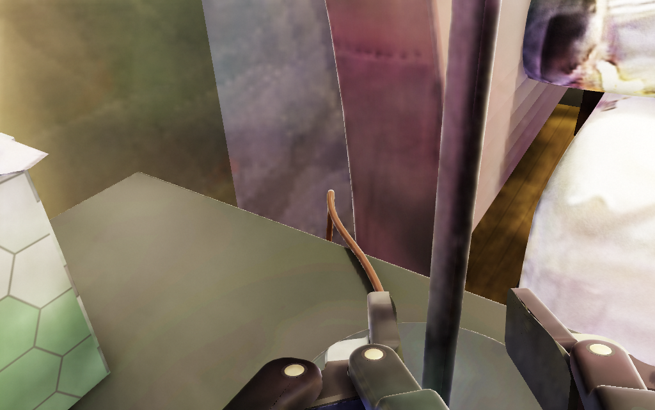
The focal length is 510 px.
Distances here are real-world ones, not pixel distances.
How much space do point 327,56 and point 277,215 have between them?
0.897 ft

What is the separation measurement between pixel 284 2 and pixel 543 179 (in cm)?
120.3

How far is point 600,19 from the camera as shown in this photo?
0.539m

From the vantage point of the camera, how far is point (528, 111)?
678 mm

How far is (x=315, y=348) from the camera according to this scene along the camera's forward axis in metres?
0.262

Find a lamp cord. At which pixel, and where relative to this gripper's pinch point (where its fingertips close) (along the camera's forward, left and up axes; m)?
(377,285), offset (0.124, 0.011, -0.009)

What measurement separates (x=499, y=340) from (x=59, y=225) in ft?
0.995

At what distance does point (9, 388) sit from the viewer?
0.211 metres

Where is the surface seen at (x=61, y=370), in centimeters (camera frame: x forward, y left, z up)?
(23.0, 11.9, -7.4)

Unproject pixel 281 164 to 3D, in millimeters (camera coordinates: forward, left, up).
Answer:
(815, 74, 64)

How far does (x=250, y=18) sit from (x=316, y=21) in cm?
15.6

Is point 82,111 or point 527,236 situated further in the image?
point 527,236

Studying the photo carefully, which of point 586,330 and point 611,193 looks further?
point 586,330

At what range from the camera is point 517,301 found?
0.501ft

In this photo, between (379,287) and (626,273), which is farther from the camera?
(626,273)

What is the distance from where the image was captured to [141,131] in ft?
1.867

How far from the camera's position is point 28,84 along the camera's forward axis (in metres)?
0.453

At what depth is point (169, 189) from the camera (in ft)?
1.319
